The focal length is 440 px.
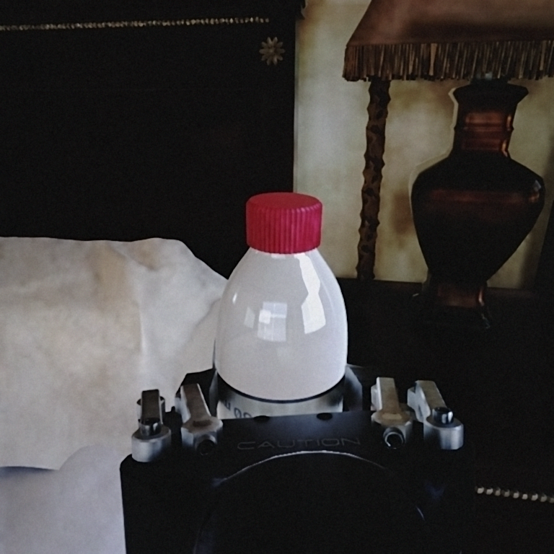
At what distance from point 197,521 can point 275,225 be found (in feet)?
0.355

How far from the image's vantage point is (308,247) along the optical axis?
0.179 m

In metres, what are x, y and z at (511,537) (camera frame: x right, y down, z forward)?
(0.286, 0.319, 0.536)

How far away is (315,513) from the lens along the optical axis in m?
0.069

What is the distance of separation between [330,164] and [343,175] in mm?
38

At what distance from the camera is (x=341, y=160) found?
3.051 ft

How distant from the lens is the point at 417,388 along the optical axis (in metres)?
0.149

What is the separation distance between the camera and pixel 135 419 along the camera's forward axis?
53.4 centimetres

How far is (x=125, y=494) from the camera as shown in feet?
0.356

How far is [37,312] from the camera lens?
0.668 meters

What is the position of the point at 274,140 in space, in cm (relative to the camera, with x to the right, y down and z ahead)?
(-0.5, -27.0, 86.8)

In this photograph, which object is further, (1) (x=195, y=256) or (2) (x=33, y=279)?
(1) (x=195, y=256)

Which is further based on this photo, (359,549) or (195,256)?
(195,256)

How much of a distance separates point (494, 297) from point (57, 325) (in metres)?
0.815

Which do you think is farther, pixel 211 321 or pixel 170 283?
pixel 211 321

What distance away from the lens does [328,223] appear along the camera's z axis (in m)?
0.985

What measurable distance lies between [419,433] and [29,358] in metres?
0.641

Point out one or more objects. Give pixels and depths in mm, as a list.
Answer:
- bedside lamp (473, 205): 655 mm
